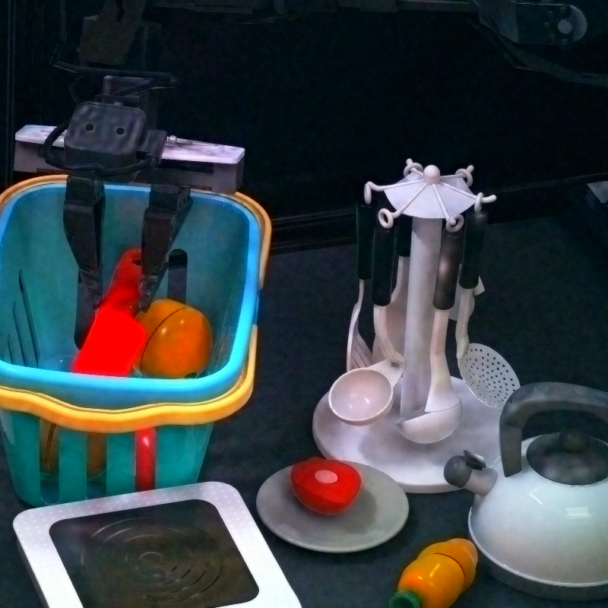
- What's the distance from my viewpoint to the teal basket seen at <219, 280>? In metres, please.
= 2.48
- the red strawberry seen at <324, 488> how wide
In metres, please.
= 0.05
- What distance separates the toy ladle seen at <356, 400> from the red strawberry seen at <324, 488>? In metres, please.
= 0.08
